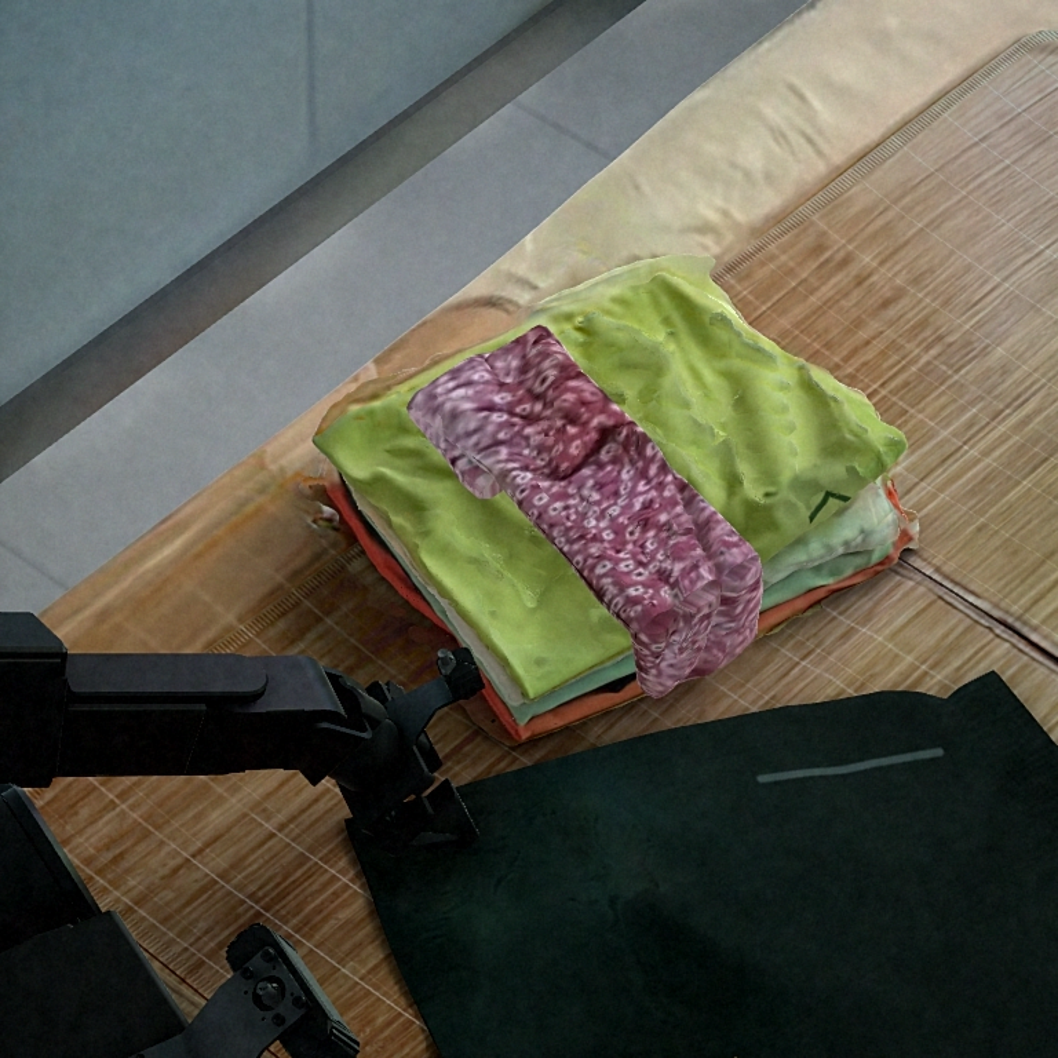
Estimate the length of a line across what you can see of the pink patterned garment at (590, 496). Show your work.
Actual size ≈ 30.5 cm
Edges: (468, 357), (733, 659)
Apparent size = sqrt((733 - 468)^2 + (659 - 357)^2) = 402 px
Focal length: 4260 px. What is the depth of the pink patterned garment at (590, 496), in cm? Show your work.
Distance = focal length * actual size / apparent size = 4260 * 30.5 / 402 = 323.2 cm
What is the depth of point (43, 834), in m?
2.482
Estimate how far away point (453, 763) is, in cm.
317.0
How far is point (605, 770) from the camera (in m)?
3.153
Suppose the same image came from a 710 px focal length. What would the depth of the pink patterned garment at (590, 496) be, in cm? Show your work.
Distance = focal length * actual size / apparent size = 710 * 30.5 / 402 = 53.9 cm
